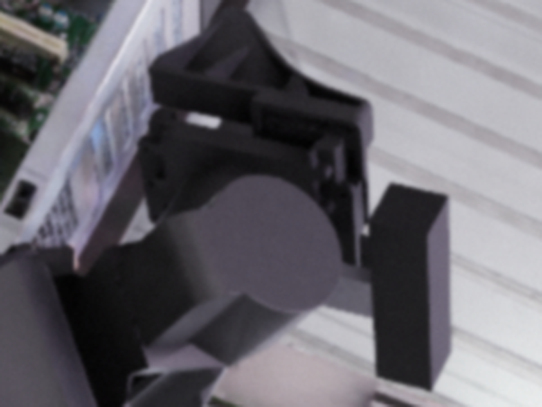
Which is the closer of the two, pixel <190, 97> or pixel <367, 403>? Answer in a sentence.
Answer: That would be pixel <190, 97>.
Is pixel <214, 138> out past 1.7 m from the camera? (yes/no)
Answer: No.
what depth is pixel <176, 304> at
Roughly is fine. Tell me briefly.
Answer: About 0.71 m.
Ranking pixel <327, 187> and pixel <86, 234> by distance from the camera, which comes out farther? Answer in a sentence.
Answer: It's pixel <86, 234>.
